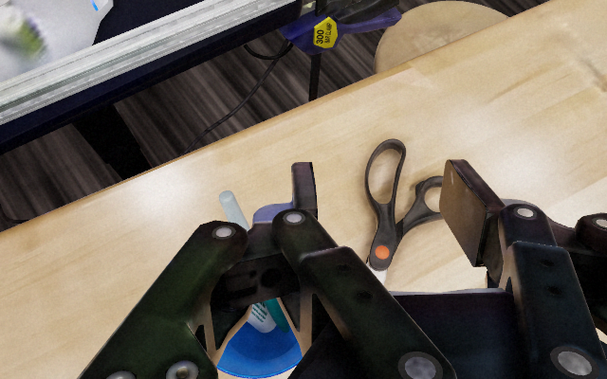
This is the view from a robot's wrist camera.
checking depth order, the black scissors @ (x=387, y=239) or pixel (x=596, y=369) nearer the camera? pixel (x=596, y=369)
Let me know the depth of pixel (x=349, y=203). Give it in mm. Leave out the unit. 379
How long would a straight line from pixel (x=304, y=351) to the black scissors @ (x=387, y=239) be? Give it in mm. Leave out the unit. 250
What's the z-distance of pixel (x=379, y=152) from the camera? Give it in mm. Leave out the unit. 388
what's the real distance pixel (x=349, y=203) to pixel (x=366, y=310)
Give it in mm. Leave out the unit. 296
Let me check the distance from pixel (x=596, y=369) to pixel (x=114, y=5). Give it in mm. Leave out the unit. 544
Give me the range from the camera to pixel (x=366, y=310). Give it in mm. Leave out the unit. 84
